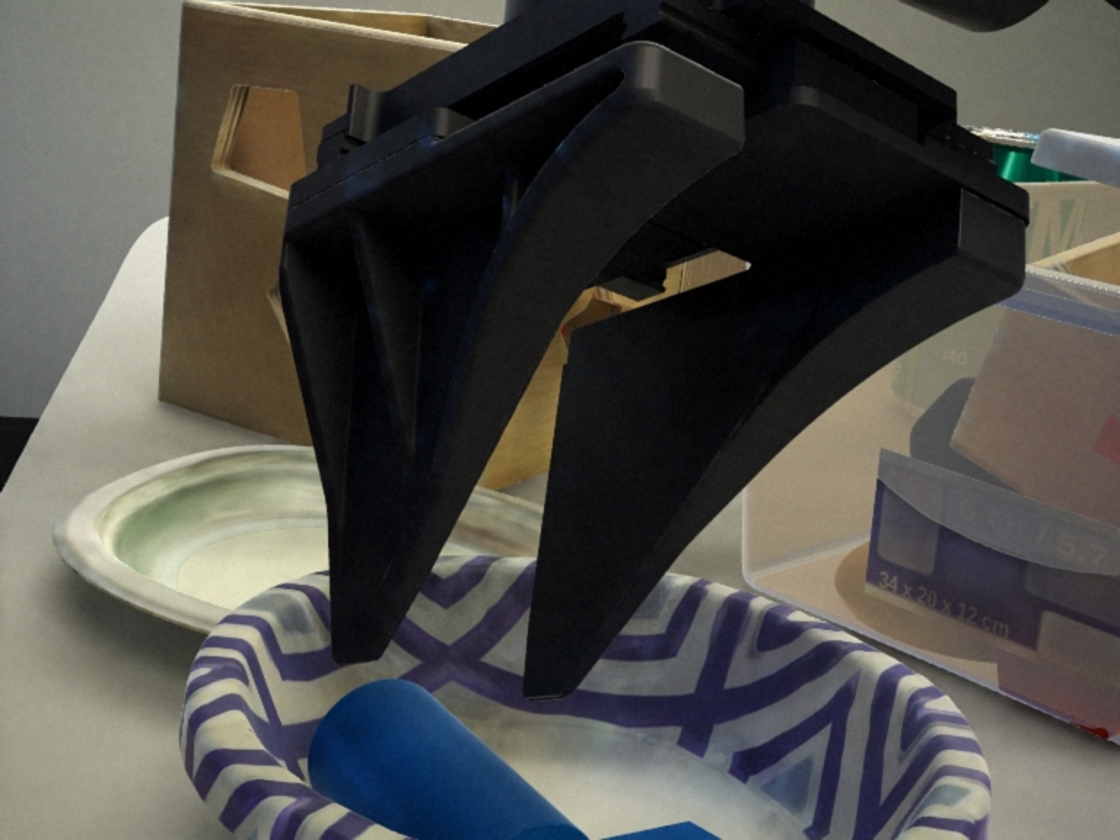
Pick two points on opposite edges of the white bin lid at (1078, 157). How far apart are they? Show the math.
Physical size ≈ 1.5 cm
Edge pixels: (1074, 176), (1085, 134)
Size in the image = √((1085 - 1074)² + (176 - 134)²) = 43 px
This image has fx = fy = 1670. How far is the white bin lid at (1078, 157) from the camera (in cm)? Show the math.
Depth = focal length × physical size / size in the image = 1670 × 1.5 / 43 = 58.3 cm
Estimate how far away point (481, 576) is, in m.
0.372
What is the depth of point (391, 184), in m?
0.278
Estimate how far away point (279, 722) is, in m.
0.321
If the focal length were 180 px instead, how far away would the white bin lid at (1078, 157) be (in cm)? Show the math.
Depth = focal length × physical size / size in the image = 180 × 1.5 / 43 = 6.3 cm
